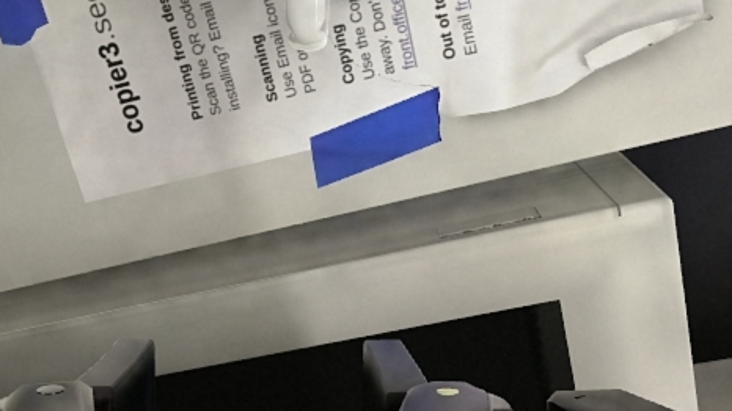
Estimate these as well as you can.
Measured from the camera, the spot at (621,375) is 37 cm away.
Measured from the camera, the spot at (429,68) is 34 cm away.
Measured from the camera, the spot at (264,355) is 37 cm away.
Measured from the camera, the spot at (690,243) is 54 cm away.
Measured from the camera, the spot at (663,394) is 38 cm away.
